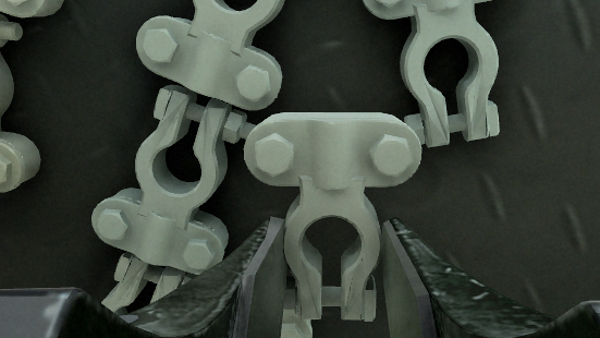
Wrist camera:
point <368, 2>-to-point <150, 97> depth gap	0.029 m
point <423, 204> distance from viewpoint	0.183 m
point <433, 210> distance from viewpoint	0.183 m
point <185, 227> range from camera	0.177 m
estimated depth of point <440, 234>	0.186 m
